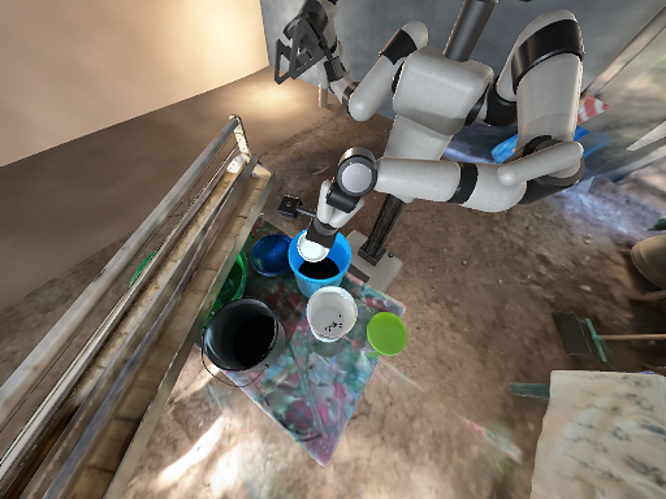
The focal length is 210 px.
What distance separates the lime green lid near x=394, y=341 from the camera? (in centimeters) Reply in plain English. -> The range from the camera to the lime green lid near x=394, y=341 is 67.6 cm.
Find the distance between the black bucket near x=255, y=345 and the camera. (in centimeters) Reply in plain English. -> The black bucket near x=255, y=345 appears at a camera distance of 64.4 cm.
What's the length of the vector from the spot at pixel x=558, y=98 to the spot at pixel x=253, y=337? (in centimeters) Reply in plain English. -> The distance of the spot at pixel x=558, y=98 from the spot at pixel x=253, y=337 is about 85.6 cm.
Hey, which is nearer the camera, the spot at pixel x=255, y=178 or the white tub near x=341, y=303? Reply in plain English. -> Of the spot at pixel x=255, y=178 and the white tub near x=341, y=303, the camera is closer to the white tub near x=341, y=303.
